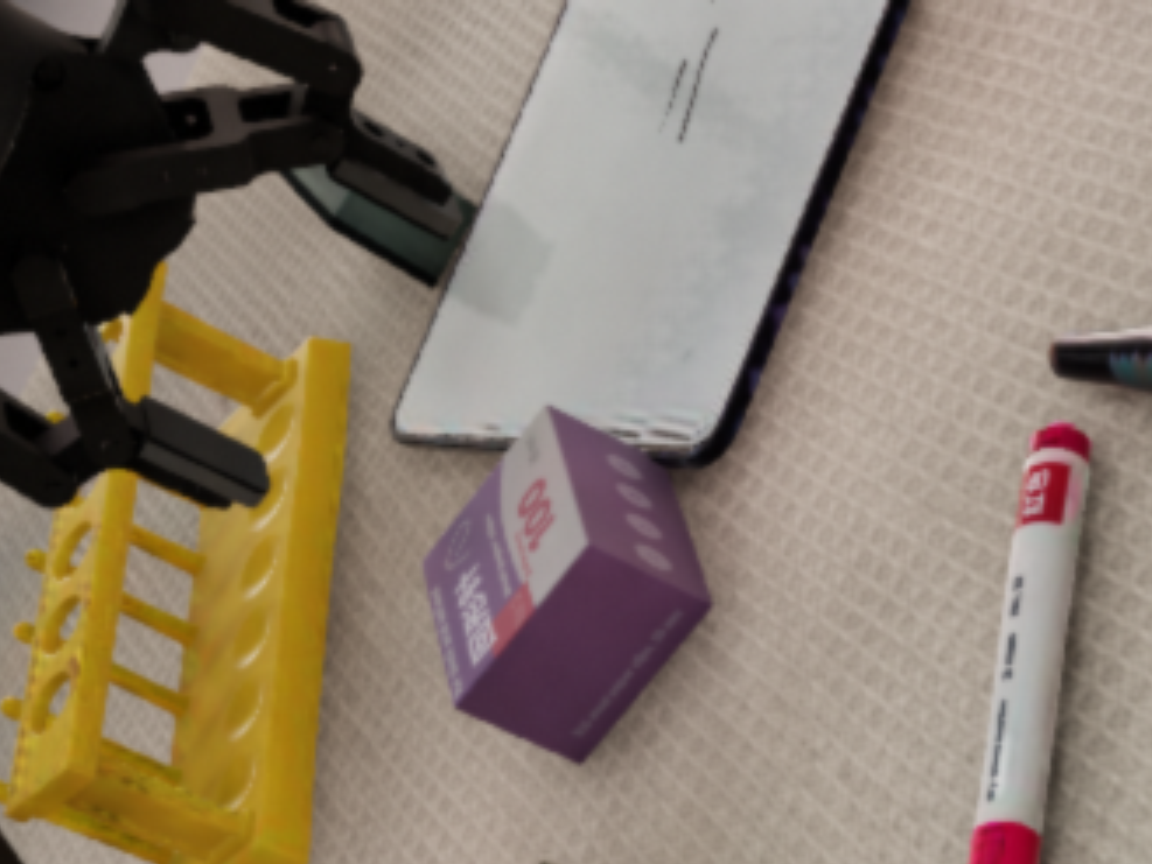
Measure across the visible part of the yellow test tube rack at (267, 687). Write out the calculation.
True span ≈ 9.6 cm
Edges: (42, 592), (325, 639)
Apparent span = √((325 − 42)² + (639 − 592)²) = 287 px
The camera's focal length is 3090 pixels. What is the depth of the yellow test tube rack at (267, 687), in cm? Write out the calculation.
Distance from the camera = focal length × true span / apparent span = 3090 × 9.6 / 287 = 103.4 cm
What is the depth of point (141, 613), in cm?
109.8
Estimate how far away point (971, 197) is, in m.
0.839
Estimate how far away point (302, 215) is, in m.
1.237
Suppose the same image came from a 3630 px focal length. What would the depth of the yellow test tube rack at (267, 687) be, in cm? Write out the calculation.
Distance from the camera = focal length × true span / apparent span = 3630 × 9.6 / 287 = 121.4 cm
